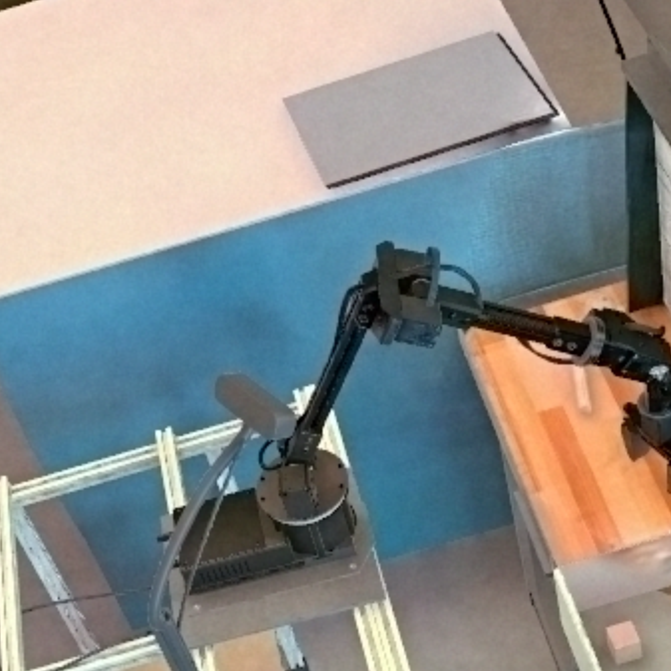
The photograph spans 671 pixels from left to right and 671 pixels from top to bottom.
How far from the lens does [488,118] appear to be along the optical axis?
193.5cm

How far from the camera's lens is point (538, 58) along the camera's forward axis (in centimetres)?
322.2

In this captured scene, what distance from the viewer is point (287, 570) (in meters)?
1.616

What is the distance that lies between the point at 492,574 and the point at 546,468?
1.991 feet

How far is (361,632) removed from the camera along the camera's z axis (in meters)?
1.560

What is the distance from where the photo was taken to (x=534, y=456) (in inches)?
69.36

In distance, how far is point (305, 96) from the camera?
2.050 m

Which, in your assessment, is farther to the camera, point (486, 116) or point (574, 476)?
point (486, 116)

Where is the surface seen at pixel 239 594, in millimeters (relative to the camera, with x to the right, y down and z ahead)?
(-102, 277, 1609)

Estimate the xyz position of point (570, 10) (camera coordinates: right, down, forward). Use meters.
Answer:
(0.506, -0.700, 3.320)

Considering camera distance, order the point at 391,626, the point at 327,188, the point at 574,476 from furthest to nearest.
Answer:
the point at 327,188, the point at 574,476, the point at 391,626

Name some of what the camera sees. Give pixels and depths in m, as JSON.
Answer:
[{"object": "laptop", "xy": [423, 90], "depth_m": 2.005}]

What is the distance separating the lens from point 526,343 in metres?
1.472

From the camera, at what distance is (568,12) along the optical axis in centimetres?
331.7

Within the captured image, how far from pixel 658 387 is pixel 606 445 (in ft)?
0.923

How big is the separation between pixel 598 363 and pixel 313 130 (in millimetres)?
663

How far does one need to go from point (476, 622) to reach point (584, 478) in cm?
60.0
